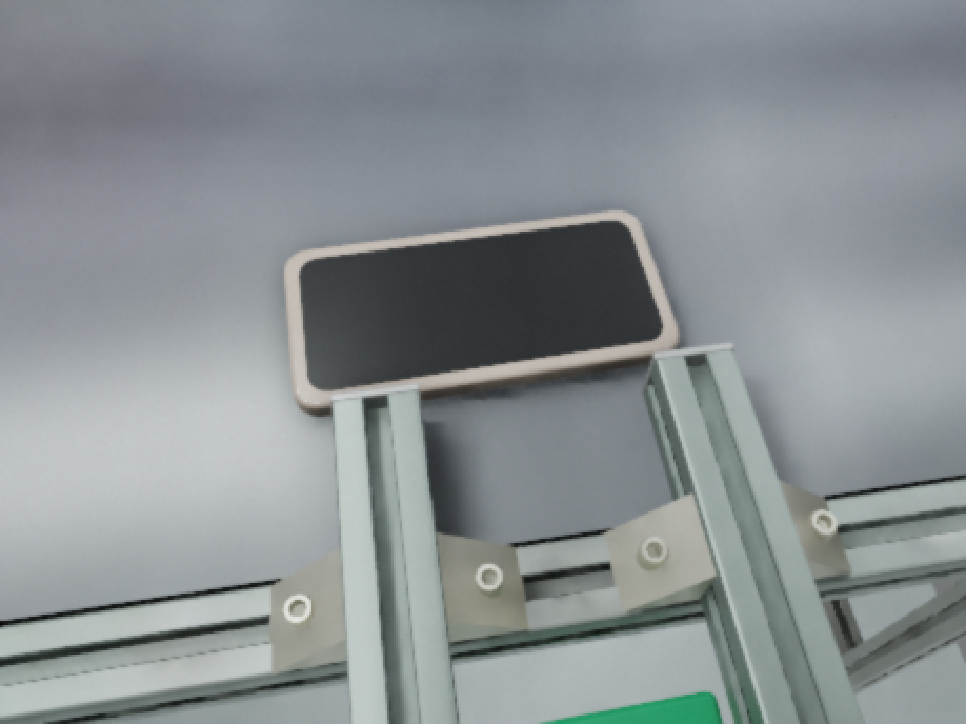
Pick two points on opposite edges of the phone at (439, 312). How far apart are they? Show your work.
True size ≈ 14.9 cm
Opposite edges: (288, 337), (660, 278)
Apparent size = √((660 − 288)² + (337 − 278)²) = 377 px
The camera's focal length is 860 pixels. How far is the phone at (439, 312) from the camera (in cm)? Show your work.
Depth = focal length × true size ÷ apparent size = 860 × 14.9 ÷ 377 = 34.0 cm
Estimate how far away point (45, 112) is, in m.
0.395
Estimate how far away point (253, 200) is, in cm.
37.4
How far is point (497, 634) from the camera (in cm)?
28.2
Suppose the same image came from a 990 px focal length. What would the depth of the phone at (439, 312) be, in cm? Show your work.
Depth = focal length × true size ÷ apparent size = 990 × 14.9 ÷ 377 = 39.1 cm
